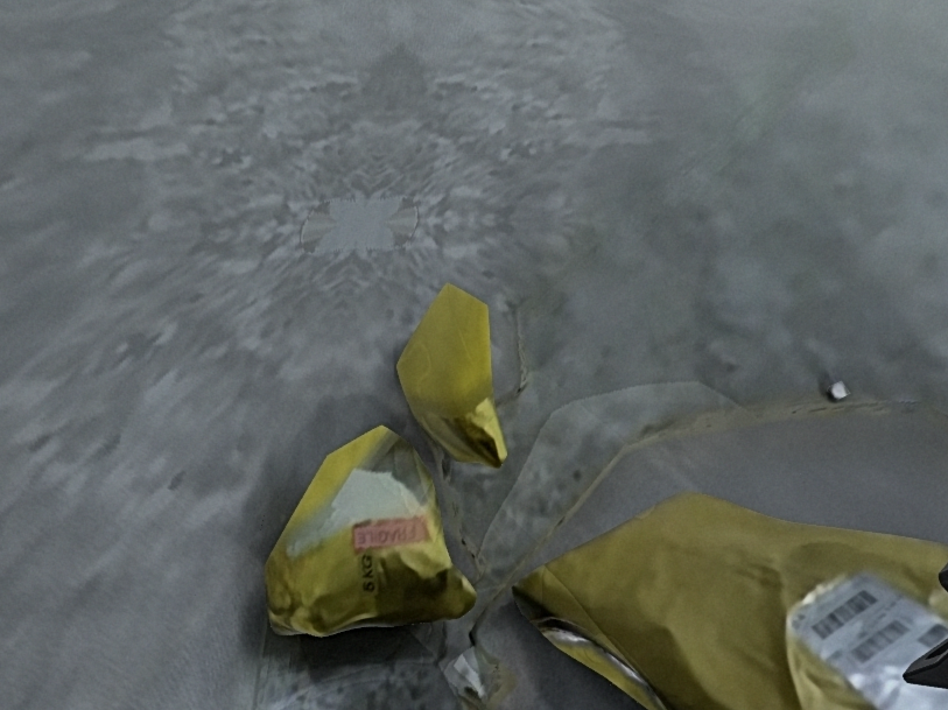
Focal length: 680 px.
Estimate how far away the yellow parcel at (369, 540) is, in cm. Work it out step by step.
Physical size ≈ 18.7 cm
Endpoints: (264, 581), (440, 513)
Size in pixels = sqrt((440 - 264)^2 + (581 - 513)^2) = 189 px
Distance from the camera = focal length * physical size / size in pixels = 680 * 18.7 / 189 = 67.3 cm
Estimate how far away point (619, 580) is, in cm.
62.6
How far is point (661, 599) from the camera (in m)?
0.593
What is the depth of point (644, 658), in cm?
57.3
